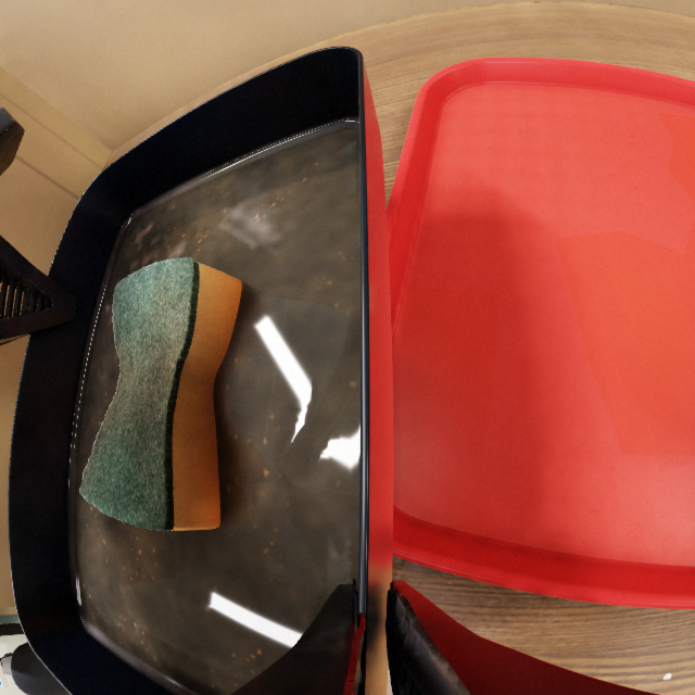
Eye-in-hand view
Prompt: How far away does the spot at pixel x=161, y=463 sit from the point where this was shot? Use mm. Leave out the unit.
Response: 92

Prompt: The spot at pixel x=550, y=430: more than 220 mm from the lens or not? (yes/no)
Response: no

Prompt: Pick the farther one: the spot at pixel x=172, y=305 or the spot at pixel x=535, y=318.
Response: spot at pixel x=535, y=318

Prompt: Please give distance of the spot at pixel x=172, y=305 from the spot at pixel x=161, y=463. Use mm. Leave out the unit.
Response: 51

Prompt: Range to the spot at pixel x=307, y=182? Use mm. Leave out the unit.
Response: 135

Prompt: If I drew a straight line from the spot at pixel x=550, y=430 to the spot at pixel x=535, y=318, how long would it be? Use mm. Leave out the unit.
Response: 48

